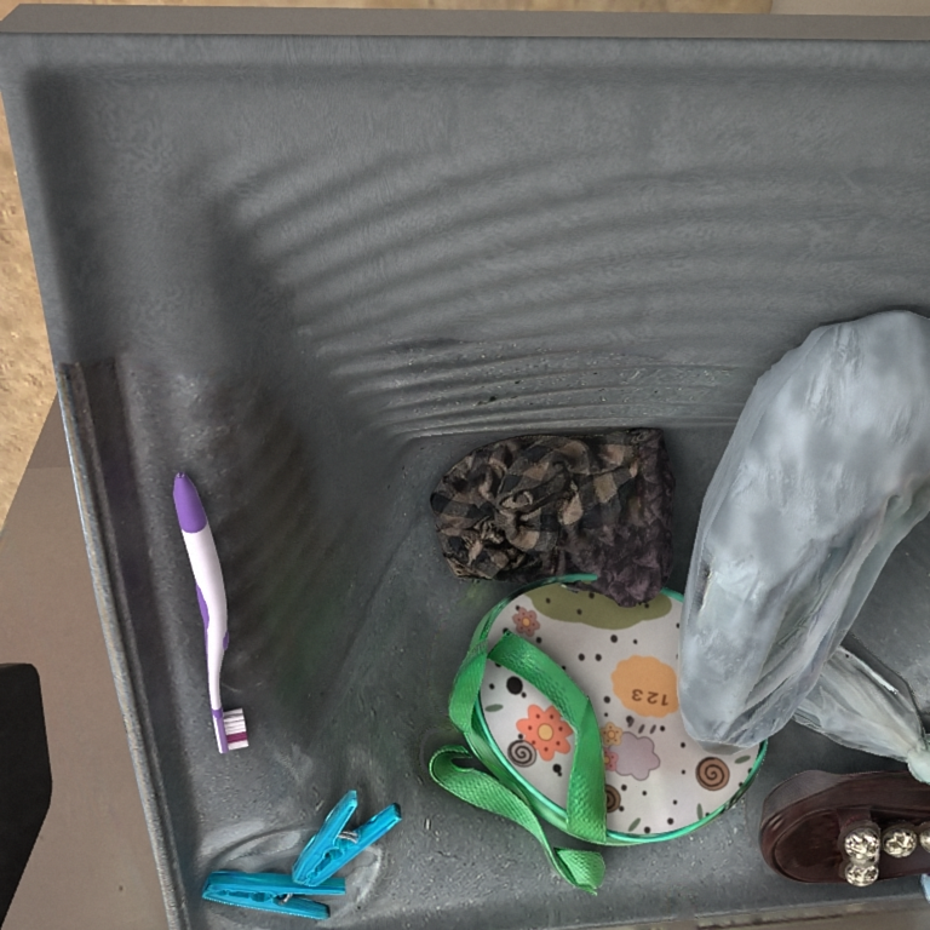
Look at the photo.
<question>Which way is the plastic bag near (804, 529) from the gripper, left or right?</question>
<answer>I'd say right.</answer>
<question>In the left-right direction, how far is the spot at (572, 105) from the fingers?</question>
<answer>It comes to 1.3 in to the right.</answer>
<question>Looking at this photo, what's the depth of the plastic bag near (804, 529)?</question>
<answer>I'd estimate 19.3 in.</answer>
